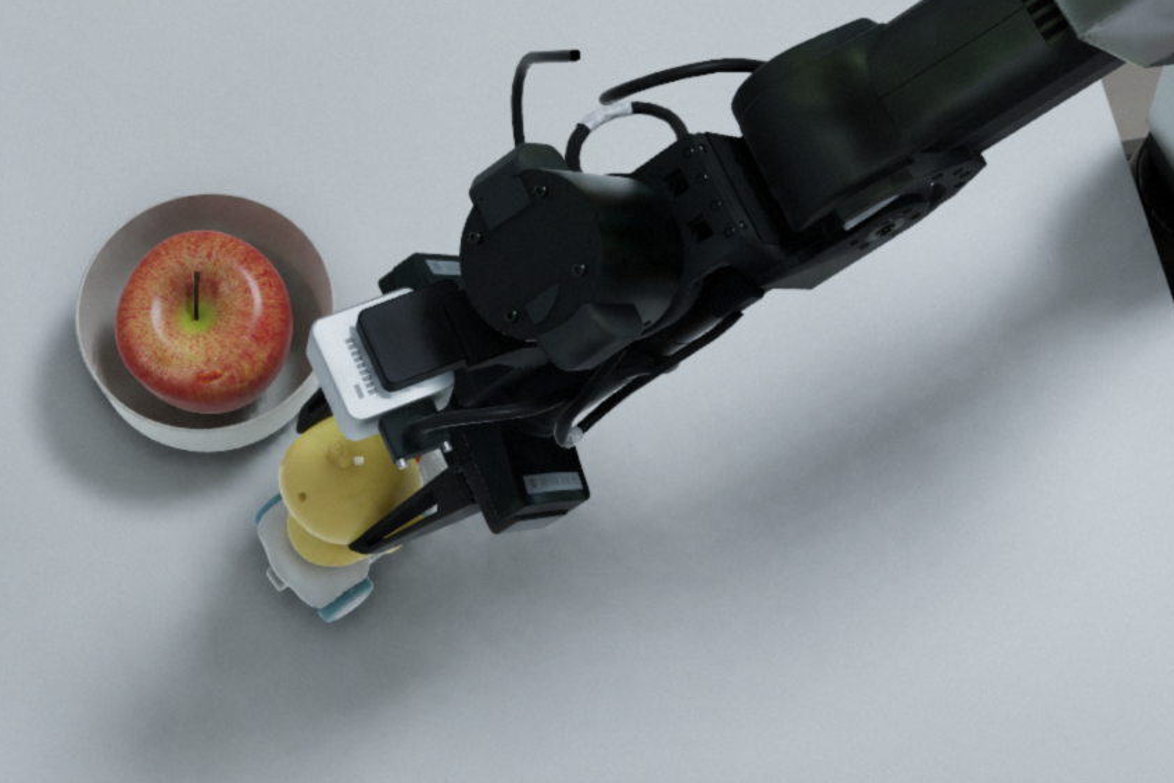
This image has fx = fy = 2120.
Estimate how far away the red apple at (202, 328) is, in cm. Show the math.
True size ~ 7.5 cm
Opposite edges: (166, 401), (245, 243)
Apparent size = sqrt((245 - 166)**2 + (401 - 243)**2) = 177 px
Distance = focal length * true size / apparent size = 2120 * 7.5 / 177 = 89.8 cm
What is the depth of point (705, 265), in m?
0.729
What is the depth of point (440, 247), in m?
1.009
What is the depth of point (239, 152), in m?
1.015
